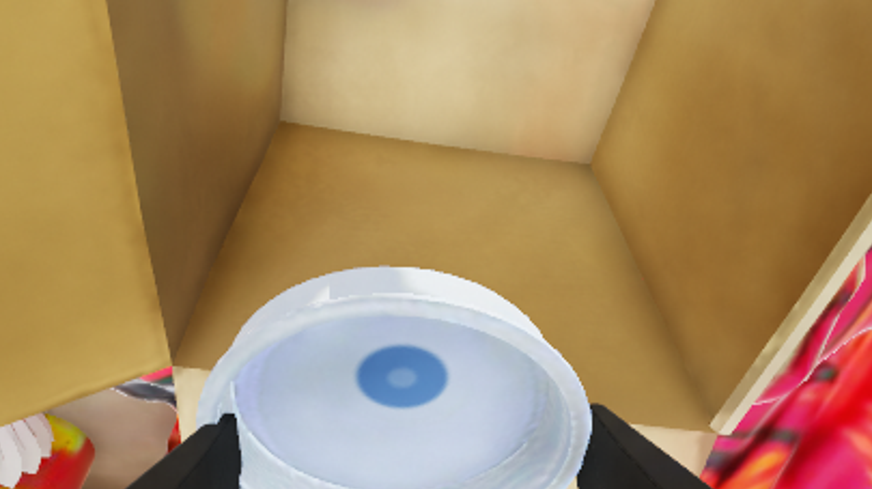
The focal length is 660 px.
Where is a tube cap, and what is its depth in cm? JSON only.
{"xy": [392, 378], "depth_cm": 11.7}
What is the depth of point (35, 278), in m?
0.125
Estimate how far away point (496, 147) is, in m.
0.277
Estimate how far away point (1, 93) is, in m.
0.103
